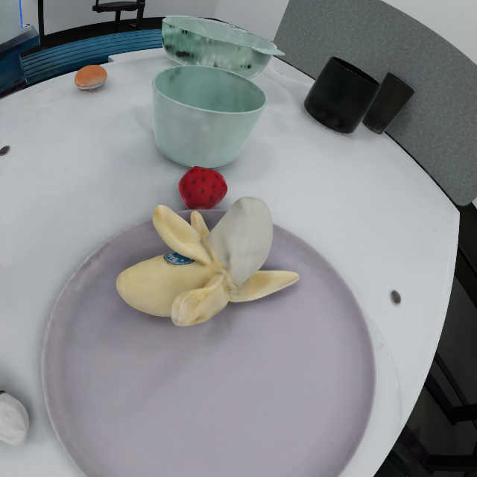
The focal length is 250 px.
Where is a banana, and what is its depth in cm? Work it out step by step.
Location: (226, 253)
Endpoints: (117, 290), (272, 225)
Span in pixels = sqrt((272 - 117)^2 + (290 - 225)^2) = 168 px
Physical span: about 10.8 cm
Distance = focal length * physical span / span in pixels = 250 * 10.8 / 168 = 16.1 cm
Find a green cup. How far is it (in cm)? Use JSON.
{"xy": [211, 136], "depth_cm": 22.4}
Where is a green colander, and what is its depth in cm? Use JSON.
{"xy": [216, 37], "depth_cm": 45.9}
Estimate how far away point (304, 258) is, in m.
0.233
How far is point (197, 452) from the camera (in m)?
0.125
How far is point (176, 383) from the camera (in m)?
0.150
